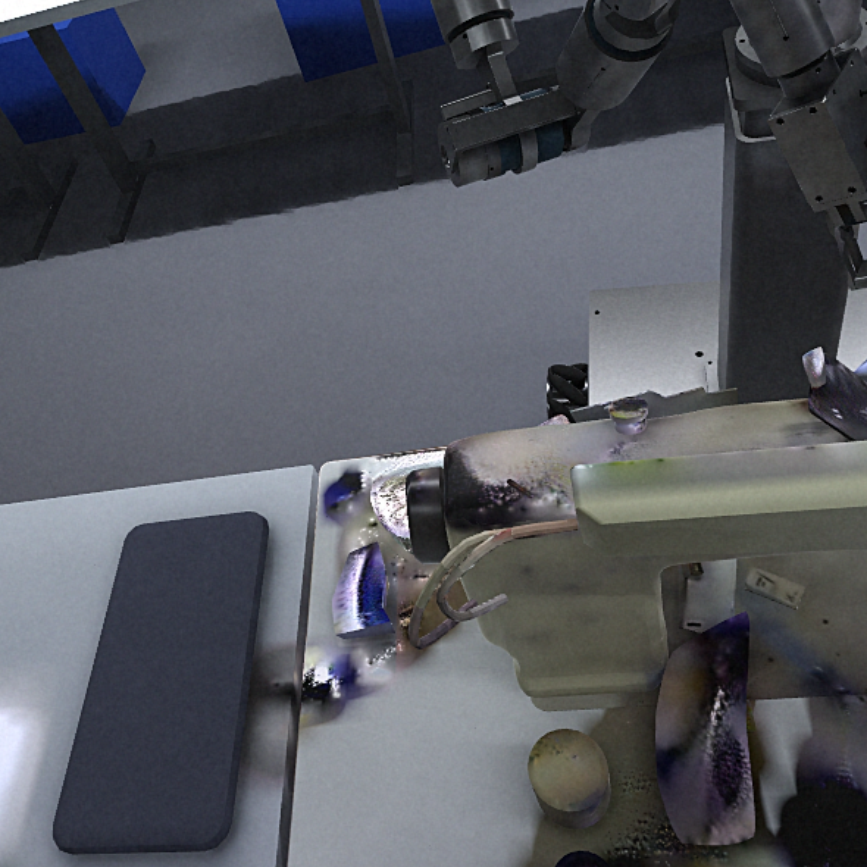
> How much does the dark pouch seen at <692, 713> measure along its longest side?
It comes to about 158 millimetres.
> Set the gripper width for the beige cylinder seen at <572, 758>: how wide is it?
Maybe 59 millimetres.
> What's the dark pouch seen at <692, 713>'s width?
68 millimetres or so.
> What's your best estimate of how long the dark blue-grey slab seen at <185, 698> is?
close to 323 millimetres
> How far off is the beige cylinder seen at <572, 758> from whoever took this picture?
670 millimetres.
